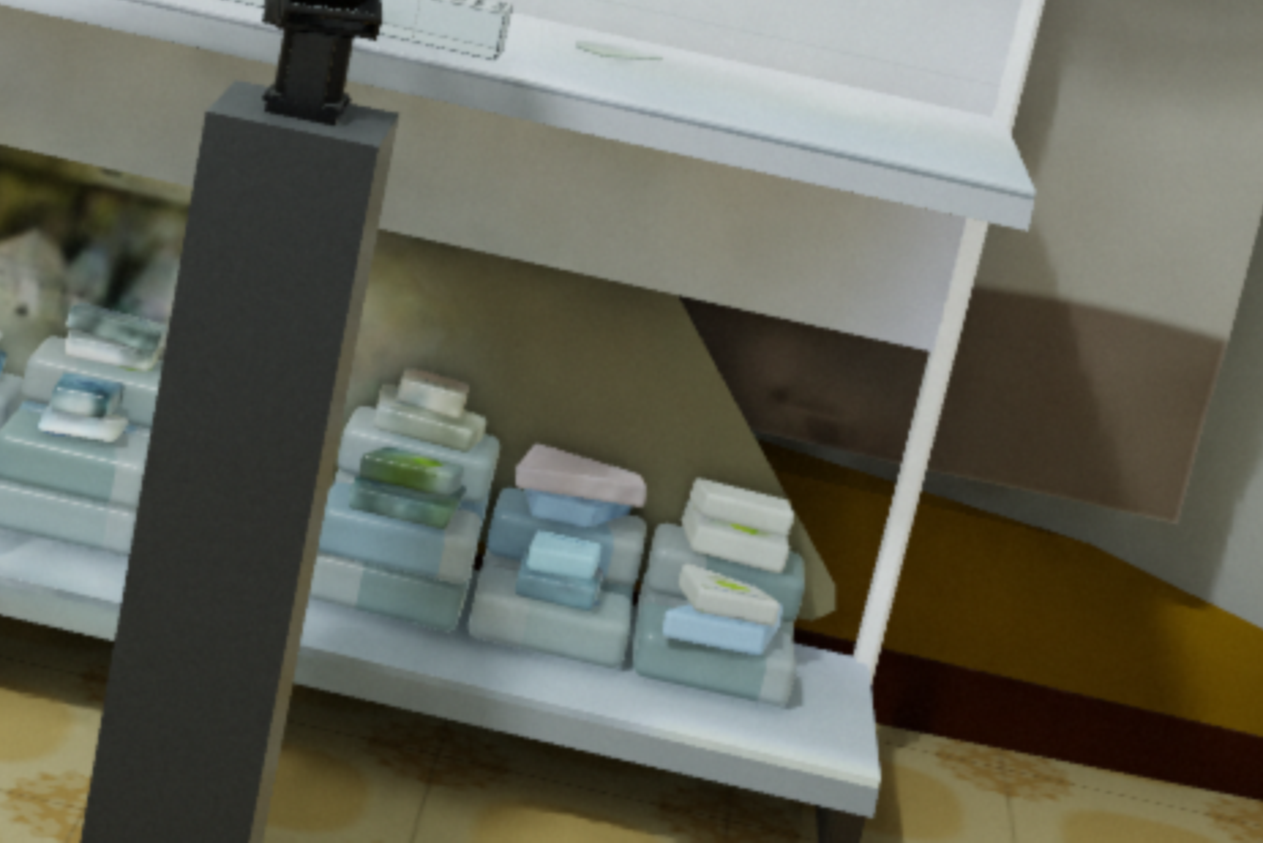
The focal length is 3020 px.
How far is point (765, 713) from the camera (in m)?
3.020
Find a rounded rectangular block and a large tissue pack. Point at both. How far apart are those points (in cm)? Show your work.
Rounded rectangular block: at (426, 421), depth ≈ 312.2 cm
Large tissue pack: at (497, 609), depth ≈ 303.9 cm
Difference across the image ≈ 19.6 cm
Depth difference = 312.2 − 303.9 = 8.3 cm
Total distance = √(difference across the image² + depth difference²) = √(19.6² + 8.3²) = 21.3 cm
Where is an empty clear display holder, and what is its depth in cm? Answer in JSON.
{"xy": [443, 20], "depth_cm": 283.6}
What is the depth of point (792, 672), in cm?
302.6
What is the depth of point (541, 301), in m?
3.182
